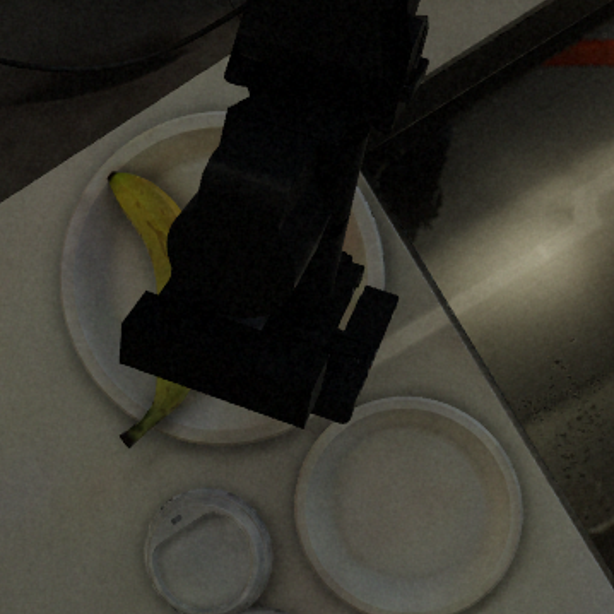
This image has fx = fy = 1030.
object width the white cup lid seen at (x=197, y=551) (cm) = 9.1
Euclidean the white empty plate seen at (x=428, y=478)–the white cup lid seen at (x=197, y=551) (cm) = 16.8
